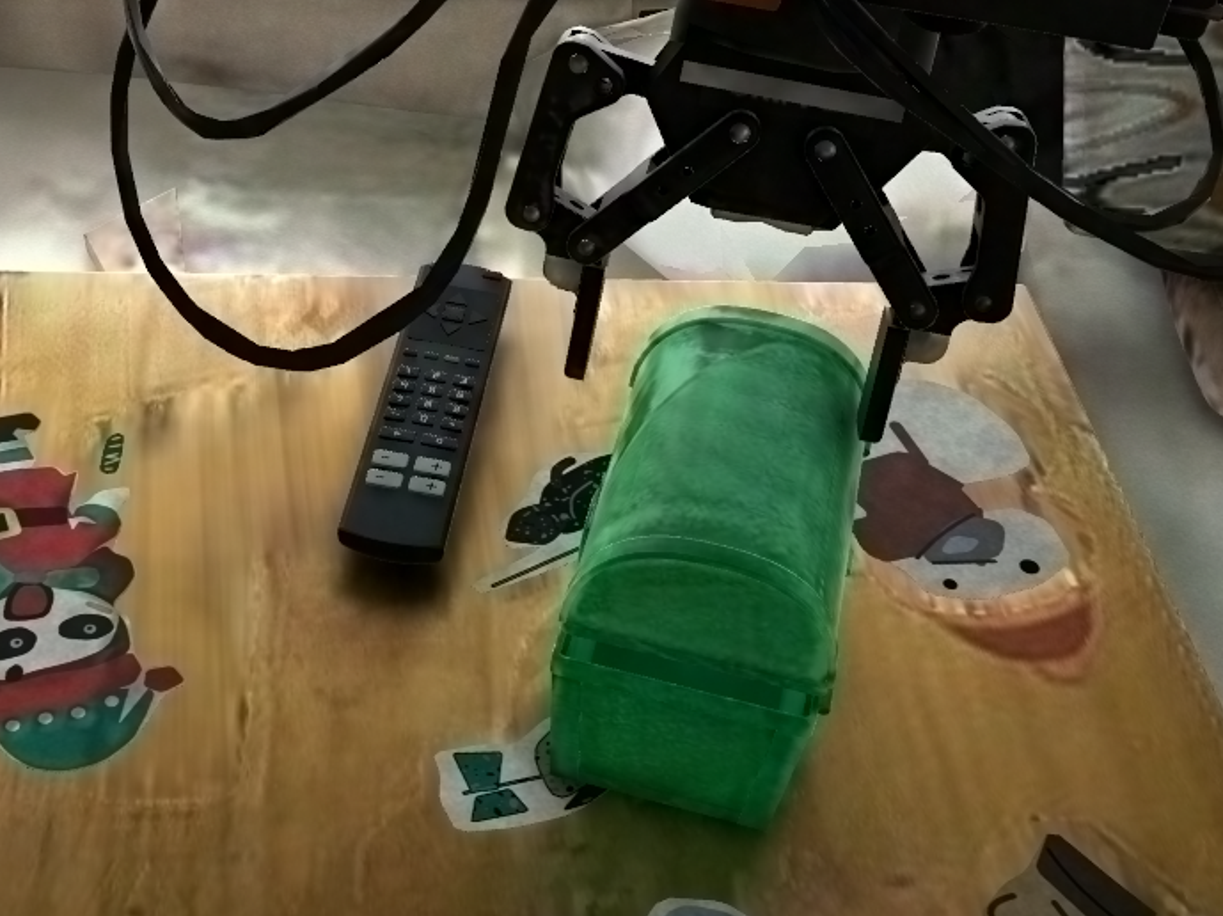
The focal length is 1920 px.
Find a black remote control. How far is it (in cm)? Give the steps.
Pixel: (414, 513)
Opposite edges: (378, 400), (477, 425)
Size in the image = sqrt((477 - 378)^2 + (425 - 400)^2) = 102 px
Real size ≈ 3.7 cm
Distance = focal length * real size / size in the image = 1920 * 3.7 / 102 = 69.6 cm
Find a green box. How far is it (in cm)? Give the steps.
Pixel: (753, 423)
Opposite edges: (657, 802), (786, 314)
Size in the image = sqrt((786 - 657)^2 + (802 - 314)^2) = 505 px
Real size ≈ 15.8 cm
Distance = focal length * real size / size in the image = 1920 * 15.8 / 505 = 60.1 cm
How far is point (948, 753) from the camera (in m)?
0.614
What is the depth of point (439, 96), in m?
1.805
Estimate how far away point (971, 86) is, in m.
1.602
